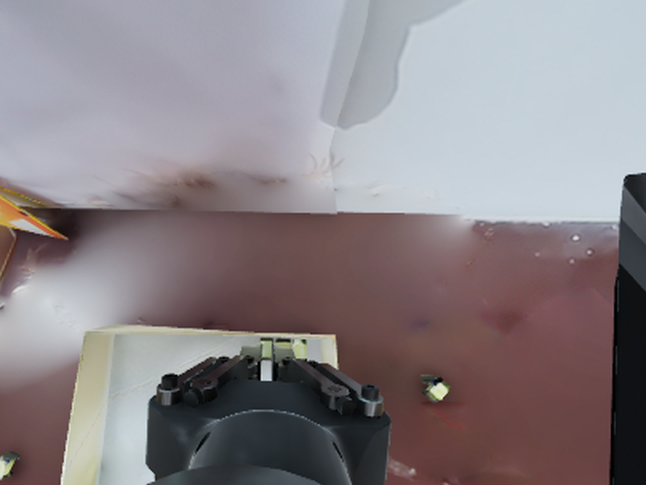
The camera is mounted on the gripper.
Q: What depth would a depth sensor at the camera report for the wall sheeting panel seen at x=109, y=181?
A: About 7.7 in.
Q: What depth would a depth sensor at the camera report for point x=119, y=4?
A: About 3.8 in.
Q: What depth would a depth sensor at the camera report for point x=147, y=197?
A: About 9.0 in.
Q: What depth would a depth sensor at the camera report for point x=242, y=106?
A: About 5.7 in.
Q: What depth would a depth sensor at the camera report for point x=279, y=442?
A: About 2.8 in.
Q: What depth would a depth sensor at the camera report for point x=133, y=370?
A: About 8.0 in.
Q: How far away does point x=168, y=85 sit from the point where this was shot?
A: About 5.0 in.
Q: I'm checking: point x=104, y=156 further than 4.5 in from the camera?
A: Yep.
